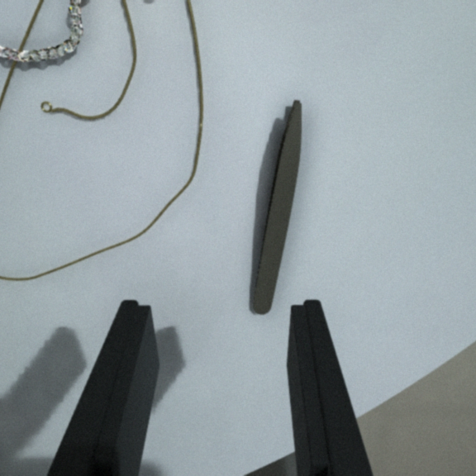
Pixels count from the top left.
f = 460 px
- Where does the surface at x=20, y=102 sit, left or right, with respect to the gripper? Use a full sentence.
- Relative to the end effector, the surface at x=20, y=102 falls on the left.
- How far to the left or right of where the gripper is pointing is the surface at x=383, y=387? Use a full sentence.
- The left/right displacement of the surface at x=383, y=387 relative to the tool tip is 7 cm to the right.
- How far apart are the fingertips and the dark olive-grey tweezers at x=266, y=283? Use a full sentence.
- From the end effector fingertips to the dark olive-grey tweezers it is 7 cm.
